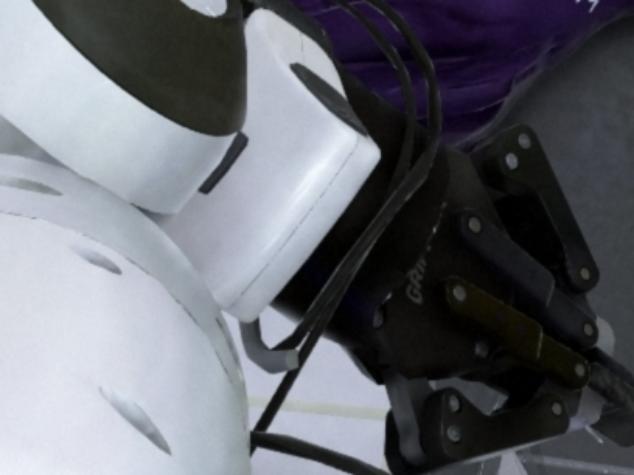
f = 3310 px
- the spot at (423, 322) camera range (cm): 103
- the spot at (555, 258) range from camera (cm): 109
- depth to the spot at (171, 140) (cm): 85
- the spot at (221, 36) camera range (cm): 87
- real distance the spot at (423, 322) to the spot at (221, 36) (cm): 19
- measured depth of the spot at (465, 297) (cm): 103
